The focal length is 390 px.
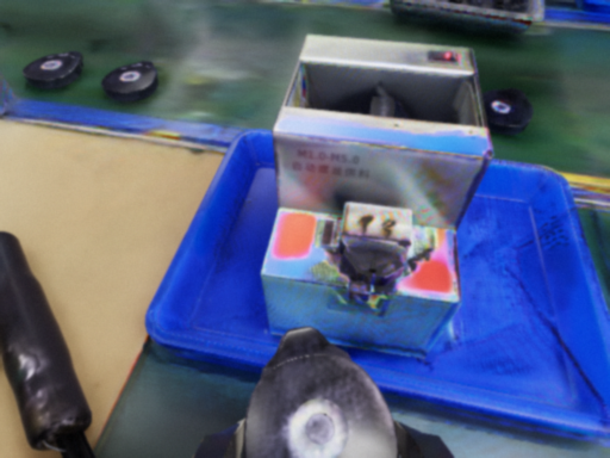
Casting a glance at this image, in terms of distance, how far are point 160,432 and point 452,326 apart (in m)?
0.23

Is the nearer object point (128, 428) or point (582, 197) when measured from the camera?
point (128, 428)

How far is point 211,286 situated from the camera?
1.112 ft

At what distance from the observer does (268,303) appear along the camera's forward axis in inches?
10.66

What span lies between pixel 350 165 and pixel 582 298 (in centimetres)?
22.2

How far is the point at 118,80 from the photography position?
20.39 inches

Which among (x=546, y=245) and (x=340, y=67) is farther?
(x=546, y=245)

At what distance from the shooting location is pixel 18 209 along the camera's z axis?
15.52 inches

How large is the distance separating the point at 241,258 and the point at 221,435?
212 millimetres

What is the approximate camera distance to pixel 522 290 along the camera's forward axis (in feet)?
1.10

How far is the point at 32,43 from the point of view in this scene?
0.62 meters

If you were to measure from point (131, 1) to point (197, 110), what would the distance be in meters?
0.38

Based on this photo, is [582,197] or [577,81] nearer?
[582,197]

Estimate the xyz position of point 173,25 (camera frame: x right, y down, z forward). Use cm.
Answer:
(-22.1, -34.0, 65.4)

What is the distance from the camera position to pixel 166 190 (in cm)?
41.0

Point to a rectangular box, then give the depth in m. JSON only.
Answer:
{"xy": [353, 125], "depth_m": 0.230}

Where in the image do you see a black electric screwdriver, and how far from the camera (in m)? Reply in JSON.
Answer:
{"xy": [42, 342], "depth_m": 0.271}

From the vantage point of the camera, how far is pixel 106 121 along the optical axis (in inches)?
18.75

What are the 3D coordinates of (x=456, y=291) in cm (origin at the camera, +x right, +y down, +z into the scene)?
(9.2, 3.8, 23.6)
